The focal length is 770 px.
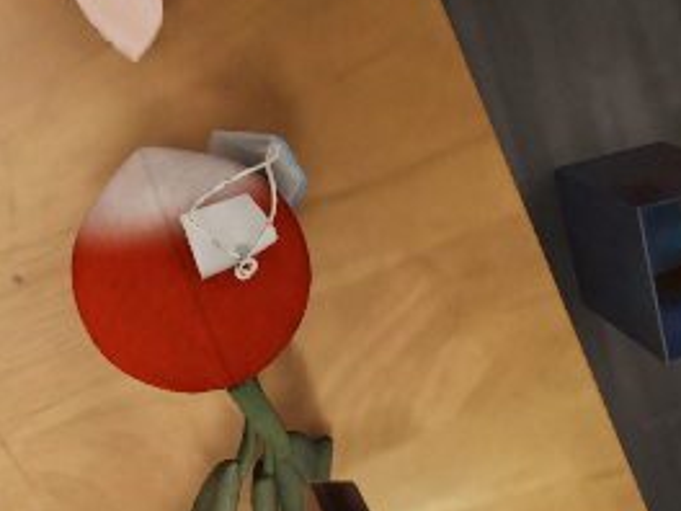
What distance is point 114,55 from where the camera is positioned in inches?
10.24

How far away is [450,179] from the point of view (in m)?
0.313

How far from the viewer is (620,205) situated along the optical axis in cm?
119.9

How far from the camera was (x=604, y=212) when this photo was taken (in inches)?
49.10

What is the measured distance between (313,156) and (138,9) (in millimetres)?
94

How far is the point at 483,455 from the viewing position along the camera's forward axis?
0.363 metres

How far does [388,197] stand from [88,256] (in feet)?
0.412

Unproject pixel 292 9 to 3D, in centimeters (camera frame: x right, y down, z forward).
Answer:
(-1.8, -8.8, 27.3)

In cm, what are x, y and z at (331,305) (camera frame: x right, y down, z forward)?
(-0.7, 1.8, 31.9)

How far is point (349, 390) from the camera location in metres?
0.335

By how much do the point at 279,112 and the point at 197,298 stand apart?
0.095m

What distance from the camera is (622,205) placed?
3.912 ft

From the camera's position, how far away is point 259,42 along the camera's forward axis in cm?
27.4

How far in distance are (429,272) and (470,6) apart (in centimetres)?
97.7
